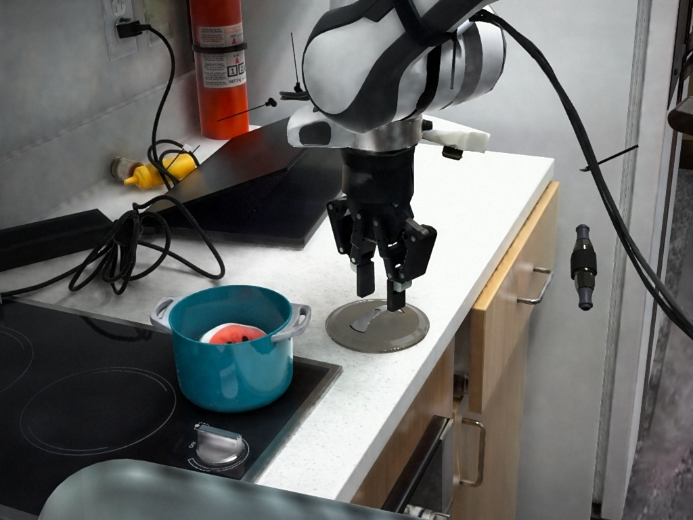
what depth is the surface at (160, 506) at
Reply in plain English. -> The surface at (160, 506) appears at a camera distance of 15 cm.
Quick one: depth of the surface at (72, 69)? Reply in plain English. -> The scene depth at the surface at (72, 69) is 133 cm.
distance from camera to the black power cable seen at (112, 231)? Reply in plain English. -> The estimated depth of the black power cable seen at (112, 231) from the camera is 105 cm.
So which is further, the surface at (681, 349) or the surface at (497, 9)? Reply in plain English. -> Seen from the camera, of the surface at (681, 349) and the surface at (497, 9) the further one is the surface at (681, 349).
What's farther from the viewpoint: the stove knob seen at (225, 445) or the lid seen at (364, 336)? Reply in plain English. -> Between the stove knob seen at (225, 445) and the lid seen at (364, 336), the greater distance from the camera belongs to the lid.
